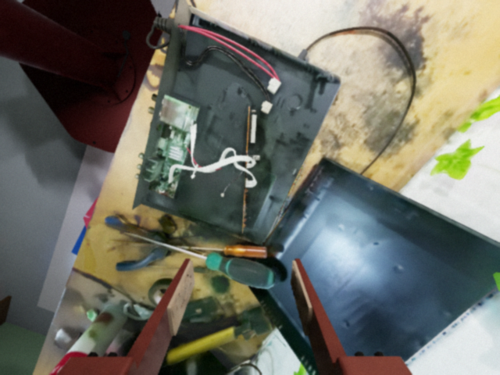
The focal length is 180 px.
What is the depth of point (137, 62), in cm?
67.1
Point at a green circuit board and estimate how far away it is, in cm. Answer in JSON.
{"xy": [173, 110], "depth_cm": 23.3}
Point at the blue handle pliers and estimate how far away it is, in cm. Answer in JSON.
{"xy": [111, 218], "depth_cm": 30.1}
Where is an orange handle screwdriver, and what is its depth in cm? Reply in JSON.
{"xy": [258, 251], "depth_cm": 29.4}
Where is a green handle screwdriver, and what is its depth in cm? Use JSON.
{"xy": [233, 269], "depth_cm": 28.8}
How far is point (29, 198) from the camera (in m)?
1.090
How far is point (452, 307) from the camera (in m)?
0.192
